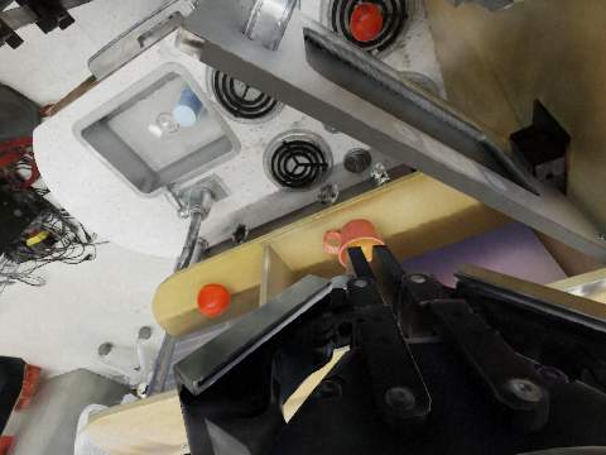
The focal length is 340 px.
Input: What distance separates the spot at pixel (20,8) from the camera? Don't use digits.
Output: three hundred sixty-nine millimetres
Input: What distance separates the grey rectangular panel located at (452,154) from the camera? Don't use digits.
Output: one hundred ninety-eight millimetres
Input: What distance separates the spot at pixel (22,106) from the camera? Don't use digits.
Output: one thousand sixty-four millimetres
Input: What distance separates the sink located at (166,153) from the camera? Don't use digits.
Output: six hundred ninety-four millimetres
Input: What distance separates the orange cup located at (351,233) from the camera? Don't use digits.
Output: three hundred ninety-eight millimetres
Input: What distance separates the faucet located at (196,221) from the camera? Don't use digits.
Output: six hundred four millimetres
